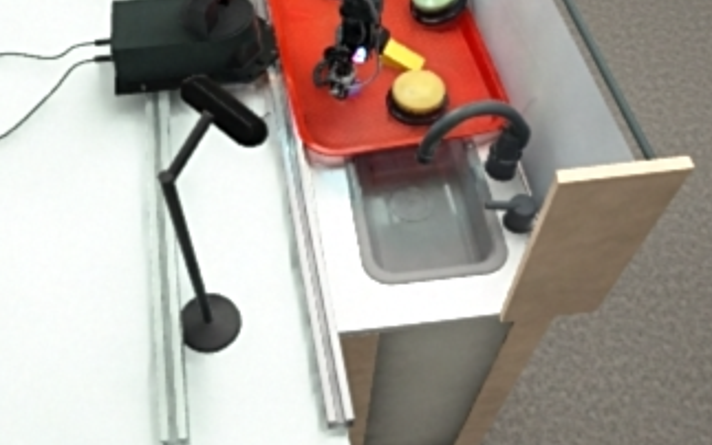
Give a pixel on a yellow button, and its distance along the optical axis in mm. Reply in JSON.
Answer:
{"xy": [417, 87], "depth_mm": 1060}

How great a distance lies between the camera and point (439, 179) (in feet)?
3.637

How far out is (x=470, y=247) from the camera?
104.6 centimetres

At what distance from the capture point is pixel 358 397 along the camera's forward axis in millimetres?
1119

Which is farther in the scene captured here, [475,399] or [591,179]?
[475,399]

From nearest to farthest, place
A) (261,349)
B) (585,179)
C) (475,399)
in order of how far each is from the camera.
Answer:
1. (585,179)
2. (261,349)
3. (475,399)

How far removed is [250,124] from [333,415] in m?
0.354

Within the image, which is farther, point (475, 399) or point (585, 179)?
point (475, 399)

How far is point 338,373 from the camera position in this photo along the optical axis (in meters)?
0.868

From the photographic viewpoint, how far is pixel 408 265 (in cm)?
103.1

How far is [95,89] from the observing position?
1125 mm

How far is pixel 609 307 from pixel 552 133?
92.7cm

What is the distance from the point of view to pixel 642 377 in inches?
66.46

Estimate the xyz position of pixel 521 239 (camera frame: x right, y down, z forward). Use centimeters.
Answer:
(20.6, 2.0, 99.0)

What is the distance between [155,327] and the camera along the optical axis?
2.916 ft

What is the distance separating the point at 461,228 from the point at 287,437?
1.259 feet

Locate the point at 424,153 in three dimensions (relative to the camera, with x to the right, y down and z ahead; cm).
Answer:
(8.2, -8.7, 95.7)

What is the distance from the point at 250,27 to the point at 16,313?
0.501m
